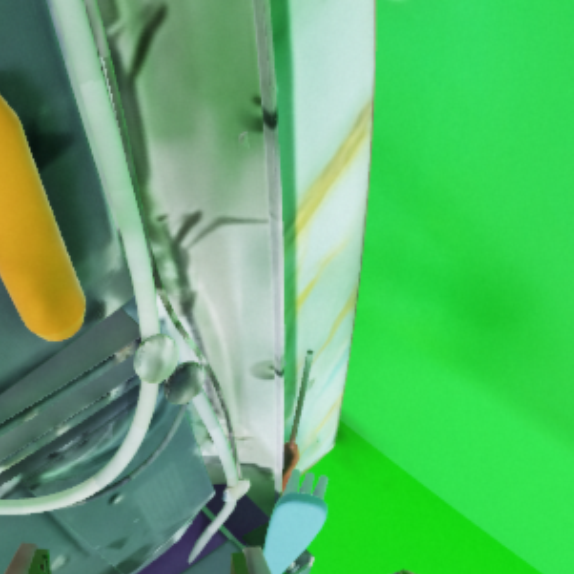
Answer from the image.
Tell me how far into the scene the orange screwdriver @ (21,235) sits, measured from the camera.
From the viewpoint of this photo, the orange screwdriver @ (21,235) is 142 millimetres away.
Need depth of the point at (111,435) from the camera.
From the viewpoint of this photo, the point at (111,435) is 241 millimetres away.
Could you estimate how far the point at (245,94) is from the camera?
The depth of the point at (245,94) is 199 millimetres.
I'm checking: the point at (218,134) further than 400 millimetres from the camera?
no
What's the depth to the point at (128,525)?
The z-distance from the camera to the point at (128,525) is 297 millimetres.
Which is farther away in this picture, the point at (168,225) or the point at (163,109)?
Of the point at (168,225) and the point at (163,109), the more remote from the camera is the point at (168,225).
